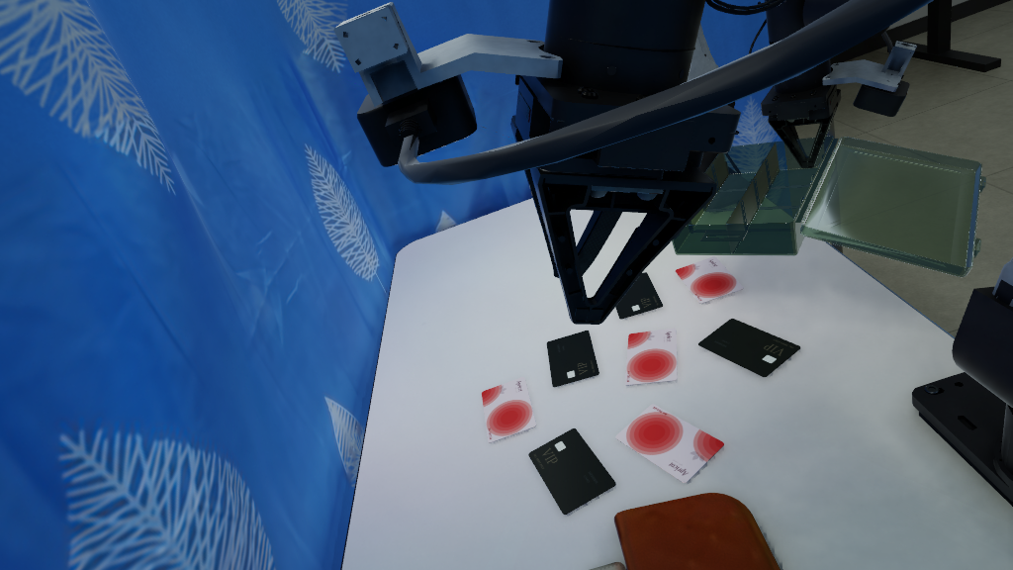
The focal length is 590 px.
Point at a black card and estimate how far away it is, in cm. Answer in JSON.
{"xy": [568, 466], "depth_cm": 55.5}
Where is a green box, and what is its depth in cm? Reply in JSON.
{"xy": [893, 219], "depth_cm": 55.9}
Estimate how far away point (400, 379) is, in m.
0.78
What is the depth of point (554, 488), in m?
0.54
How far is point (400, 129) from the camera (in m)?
0.20
